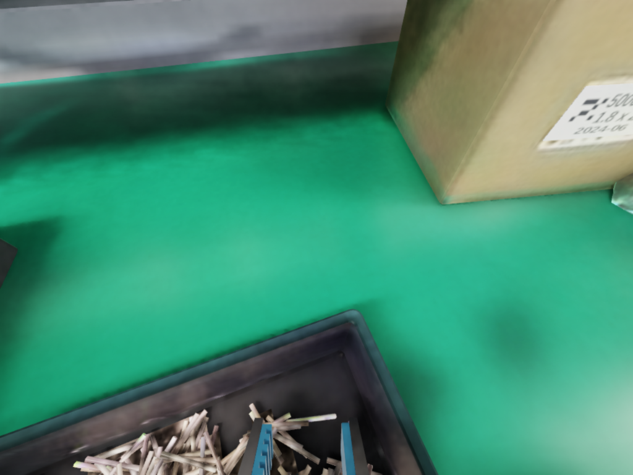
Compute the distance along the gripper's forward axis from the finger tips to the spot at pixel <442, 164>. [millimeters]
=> About 130 mm.
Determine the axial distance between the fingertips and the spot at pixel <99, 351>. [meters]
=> About 0.043 m.
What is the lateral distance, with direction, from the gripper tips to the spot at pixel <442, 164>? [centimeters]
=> Right 10.5 cm.
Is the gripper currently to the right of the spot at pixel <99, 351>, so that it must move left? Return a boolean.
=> True
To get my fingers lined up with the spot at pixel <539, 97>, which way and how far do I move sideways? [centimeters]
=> Right 13.2 cm.
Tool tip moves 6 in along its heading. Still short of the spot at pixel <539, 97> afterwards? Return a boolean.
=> False
